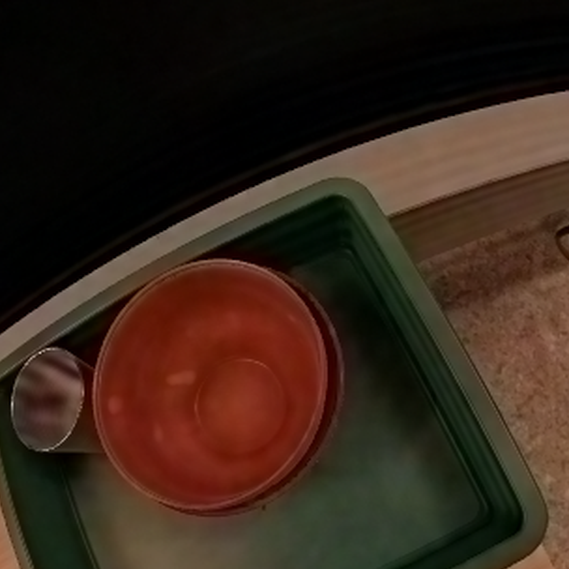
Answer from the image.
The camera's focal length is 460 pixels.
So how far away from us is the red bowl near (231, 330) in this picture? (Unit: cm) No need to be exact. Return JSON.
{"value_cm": 32}
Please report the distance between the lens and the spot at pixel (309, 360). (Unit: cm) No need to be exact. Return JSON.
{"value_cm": 28}
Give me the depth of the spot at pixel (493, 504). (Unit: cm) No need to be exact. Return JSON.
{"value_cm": 25}
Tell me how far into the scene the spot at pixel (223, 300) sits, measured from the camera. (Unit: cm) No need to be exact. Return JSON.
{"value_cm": 30}
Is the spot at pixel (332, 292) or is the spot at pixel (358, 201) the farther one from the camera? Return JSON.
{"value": "spot at pixel (332, 292)"}
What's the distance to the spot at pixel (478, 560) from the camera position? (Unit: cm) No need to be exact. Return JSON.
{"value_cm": 19}
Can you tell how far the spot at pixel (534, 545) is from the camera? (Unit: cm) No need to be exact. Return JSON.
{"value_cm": 19}
